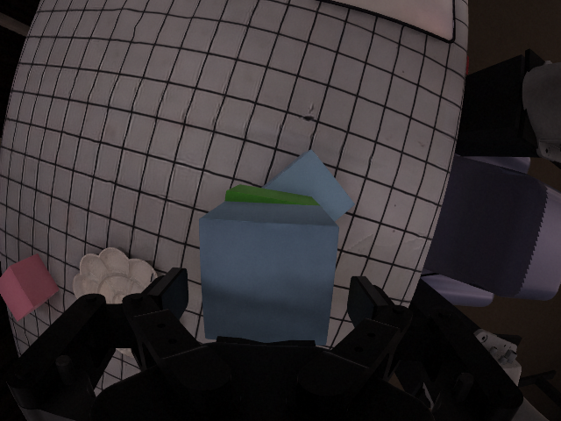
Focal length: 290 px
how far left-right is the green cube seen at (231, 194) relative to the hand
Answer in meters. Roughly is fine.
Estimate: 0.03 m left.
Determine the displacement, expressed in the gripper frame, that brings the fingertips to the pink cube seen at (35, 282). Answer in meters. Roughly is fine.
Move the gripper 0.36 m left, 0.09 m down and 0.16 m forward.
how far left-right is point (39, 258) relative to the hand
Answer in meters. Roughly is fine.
Estimate: 0.38 m left.
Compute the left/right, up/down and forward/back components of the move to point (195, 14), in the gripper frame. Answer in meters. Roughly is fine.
In the end effector's frame, the offset from the fingertips to point (195, 14) is 0.10 m left, 0.27 m up and 0.20 m forward.
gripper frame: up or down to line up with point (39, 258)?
To aim directly at point (39, 258), the end effector must shift, in its own frame, down.
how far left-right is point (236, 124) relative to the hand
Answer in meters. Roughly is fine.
Estimate: 0.04 m left.
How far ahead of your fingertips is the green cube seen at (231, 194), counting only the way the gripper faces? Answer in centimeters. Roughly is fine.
About 6 cm, forward only.
